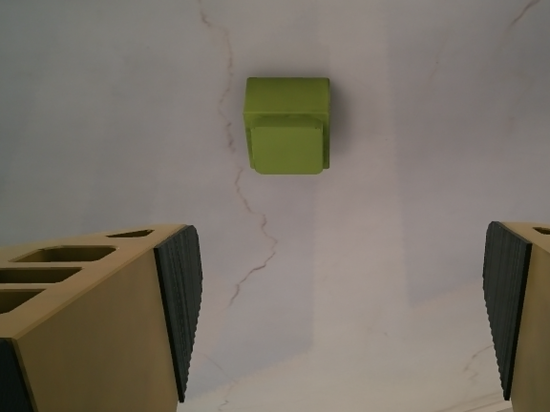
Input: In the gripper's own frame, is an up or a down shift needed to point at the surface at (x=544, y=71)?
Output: down
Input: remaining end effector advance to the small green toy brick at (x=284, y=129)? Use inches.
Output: 5.1 inches
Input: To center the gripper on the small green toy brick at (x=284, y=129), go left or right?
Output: left
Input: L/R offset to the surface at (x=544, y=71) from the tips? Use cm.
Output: 7.7 centimetres right
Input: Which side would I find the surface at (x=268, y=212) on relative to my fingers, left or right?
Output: left
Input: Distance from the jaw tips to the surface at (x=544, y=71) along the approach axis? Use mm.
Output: 150 millimetres
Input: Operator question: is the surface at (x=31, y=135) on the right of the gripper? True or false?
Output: false
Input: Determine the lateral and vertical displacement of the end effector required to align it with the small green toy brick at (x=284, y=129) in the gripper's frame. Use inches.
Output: 0.8 inches left, 1.3 inches down
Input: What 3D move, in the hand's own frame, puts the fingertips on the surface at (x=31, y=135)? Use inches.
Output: 5.1 inches left, 1.9 inches down, 6.4 inches forward
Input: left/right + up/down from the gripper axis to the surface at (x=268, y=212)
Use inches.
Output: 1.4 inches left, 3.8 inches down
